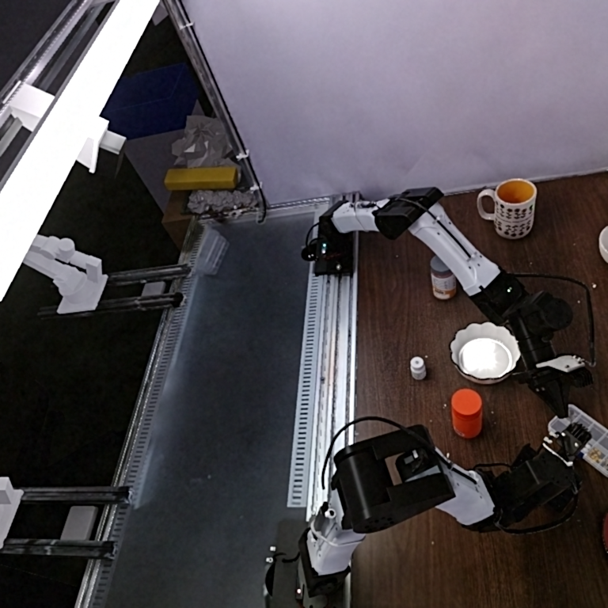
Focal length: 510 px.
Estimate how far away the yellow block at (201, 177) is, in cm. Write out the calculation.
True size: about 23.3 cm
Opposite edges: (164, 179), (237, 177)
Size in pixels = sqrt((237 - 164)^2 + (179 - 177)^2) = 73 px
Depth = focal length * true size / size in pixels = 510 * 23.3 / 73 = 162.8 cm
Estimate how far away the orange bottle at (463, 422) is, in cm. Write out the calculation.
True size: about 5.0 cm
Opposite edges: (453, 423), (481, 422)
Size in pixels = sqrt((481 - 453)^2 + (423 - 422)^2) = 28 px
Depth = focal length * true size / size in pixels = 510 * 5.0 / 28 = 91.1 cm
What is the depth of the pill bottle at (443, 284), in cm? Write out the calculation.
True size: about 5.2 cm
Opposite edges: (432, 284), (455, 284)
Size in pixels = 455 - 432 = 23 px
Depth = focal length * true size / size in pixels = 510 * 5.2 / 23 = 115.3 cm
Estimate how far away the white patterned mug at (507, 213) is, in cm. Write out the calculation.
True size: about 13.8 cm
Opposite edges: (507, 180), (507, 238)
Size in pixels = 238 - 180 = 58 px
Depth = focal length * true size / size in pixels = 510 * 13.8 / 58 = 121.3 cm
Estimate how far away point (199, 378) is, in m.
1.246
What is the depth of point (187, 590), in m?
0.956
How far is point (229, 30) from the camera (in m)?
1.167
